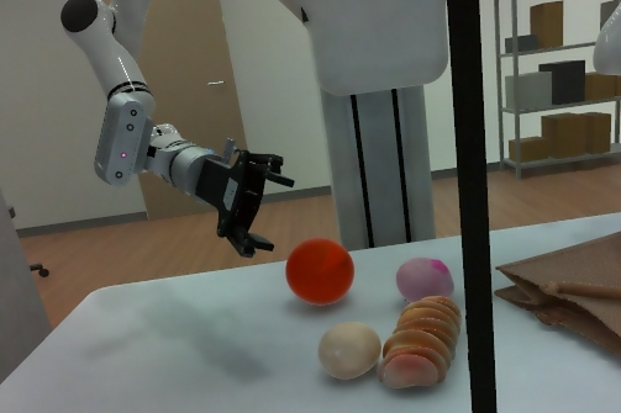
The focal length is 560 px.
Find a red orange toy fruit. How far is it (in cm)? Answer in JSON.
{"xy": [324, 282], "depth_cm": 66.2}
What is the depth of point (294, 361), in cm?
57.3
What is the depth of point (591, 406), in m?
0.443
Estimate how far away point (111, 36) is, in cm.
76.6
